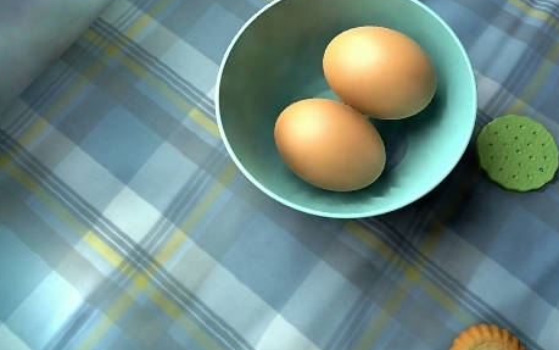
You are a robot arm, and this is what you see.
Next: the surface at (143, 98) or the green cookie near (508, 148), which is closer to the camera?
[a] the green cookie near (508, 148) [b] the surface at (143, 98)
[a]
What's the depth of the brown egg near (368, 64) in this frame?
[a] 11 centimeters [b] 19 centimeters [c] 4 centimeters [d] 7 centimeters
[b]
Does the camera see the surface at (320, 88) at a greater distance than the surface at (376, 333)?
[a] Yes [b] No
[a]
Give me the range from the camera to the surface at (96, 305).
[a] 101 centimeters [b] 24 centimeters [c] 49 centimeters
[b]
